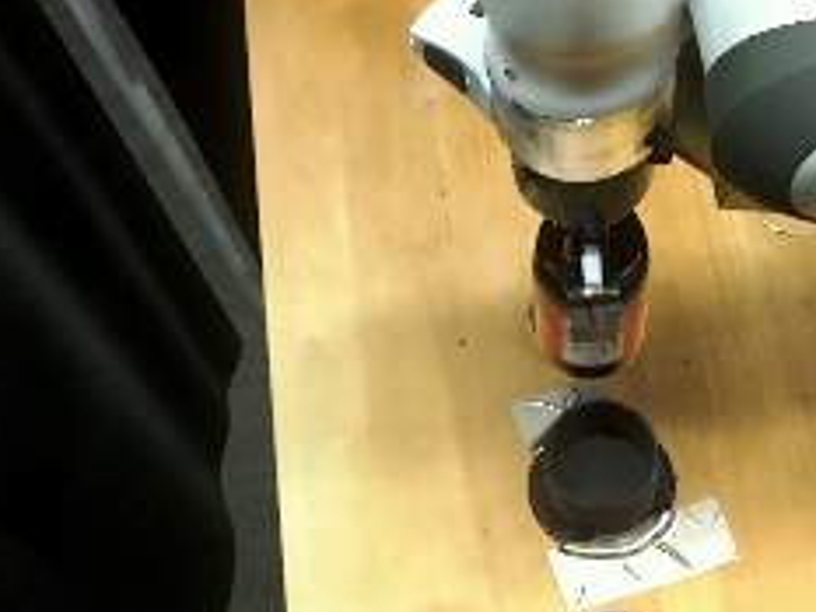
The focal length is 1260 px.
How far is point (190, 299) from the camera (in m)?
1.72
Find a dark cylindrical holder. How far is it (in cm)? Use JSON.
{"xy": [618, 480], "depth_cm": 90.7}
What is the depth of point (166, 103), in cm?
212.1
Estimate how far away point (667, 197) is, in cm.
98.8
